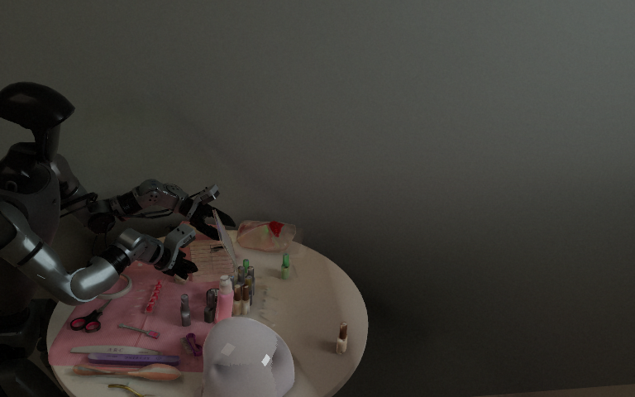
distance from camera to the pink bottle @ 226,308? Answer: 1.27 m
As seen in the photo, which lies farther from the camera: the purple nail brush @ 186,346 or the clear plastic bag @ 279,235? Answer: the clear plastic bag
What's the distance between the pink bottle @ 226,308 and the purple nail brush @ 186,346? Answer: 0.12 m
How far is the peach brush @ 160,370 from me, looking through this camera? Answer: 1.11 m
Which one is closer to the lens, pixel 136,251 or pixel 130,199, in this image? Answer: pixel 136,251
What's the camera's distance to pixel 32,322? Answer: 1.32 m
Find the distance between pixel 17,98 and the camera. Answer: 1.07 m
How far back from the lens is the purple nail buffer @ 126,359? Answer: 1.16 m
